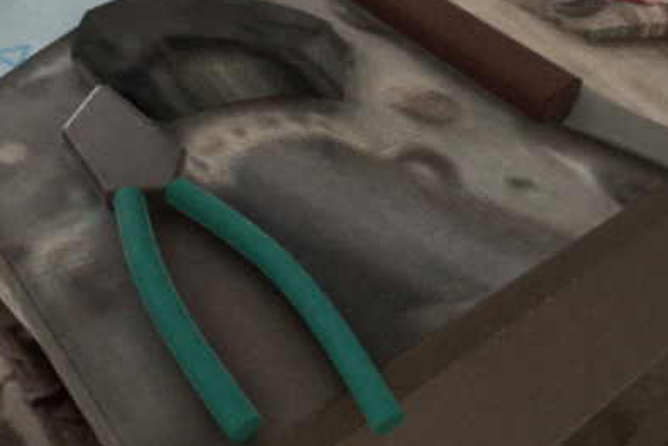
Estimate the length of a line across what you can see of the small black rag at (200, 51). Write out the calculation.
True size ≈ 10.9 cm
Edge pixels: (74, 66), (340, 36)
Apparent size = sqrt((340 - 74)^2 + (66 - 36)^2) = 268 px
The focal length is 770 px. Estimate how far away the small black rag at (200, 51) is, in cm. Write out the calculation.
Distance = focal length * true size / apparent size = 770 * 10.9 / 268 = 31.3 cm
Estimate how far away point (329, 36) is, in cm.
32.6
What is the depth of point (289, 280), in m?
0.225
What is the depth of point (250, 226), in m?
0.238
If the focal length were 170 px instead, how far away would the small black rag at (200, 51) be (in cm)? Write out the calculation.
Distance = focal length * true size / apparent size = 170 * 10.9 / 268 = 6.9 cm
